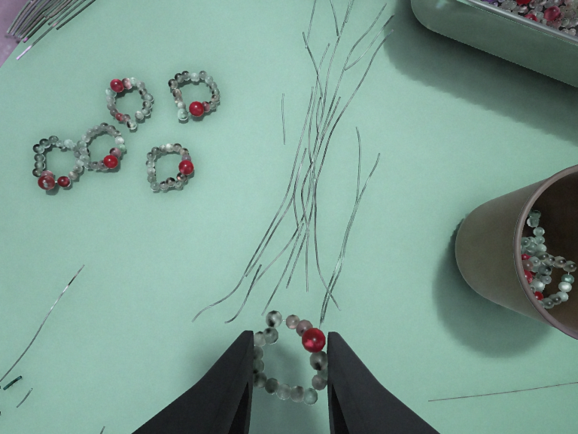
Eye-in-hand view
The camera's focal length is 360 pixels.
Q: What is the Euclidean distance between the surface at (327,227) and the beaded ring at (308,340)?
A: They're about 9.3cm apart.
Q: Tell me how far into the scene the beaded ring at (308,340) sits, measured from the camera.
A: Estimated at 10.9cm.
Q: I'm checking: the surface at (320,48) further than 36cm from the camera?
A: No
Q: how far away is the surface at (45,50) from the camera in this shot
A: I'd say 20.4cm.
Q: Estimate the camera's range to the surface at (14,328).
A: 19.2cm from the camera.
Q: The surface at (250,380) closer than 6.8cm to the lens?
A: No
